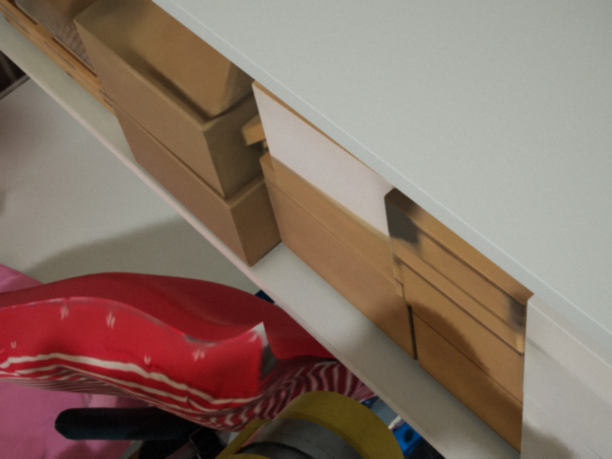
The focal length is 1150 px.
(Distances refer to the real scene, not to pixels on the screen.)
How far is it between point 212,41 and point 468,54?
0.141 meters

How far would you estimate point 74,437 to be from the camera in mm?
875

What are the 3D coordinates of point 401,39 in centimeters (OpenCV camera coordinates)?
(4.9, -9.8, 59.5)

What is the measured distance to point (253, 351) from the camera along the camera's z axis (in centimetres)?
84.5

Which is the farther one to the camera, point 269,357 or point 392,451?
point 269,357

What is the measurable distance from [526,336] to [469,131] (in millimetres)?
129

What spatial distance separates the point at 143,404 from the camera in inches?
46.52

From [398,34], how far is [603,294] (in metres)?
0.182

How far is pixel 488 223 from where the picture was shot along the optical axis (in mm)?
526

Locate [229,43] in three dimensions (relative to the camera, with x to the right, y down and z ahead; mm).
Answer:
(-41, -98, 610)

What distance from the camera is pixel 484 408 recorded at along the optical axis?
2.578 feet

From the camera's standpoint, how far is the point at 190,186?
885mm

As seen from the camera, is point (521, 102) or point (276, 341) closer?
point (521, 102)

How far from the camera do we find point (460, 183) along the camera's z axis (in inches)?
21.28

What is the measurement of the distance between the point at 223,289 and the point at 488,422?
0.333 metres

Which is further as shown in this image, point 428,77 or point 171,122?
point 171,122

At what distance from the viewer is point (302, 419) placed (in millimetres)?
556
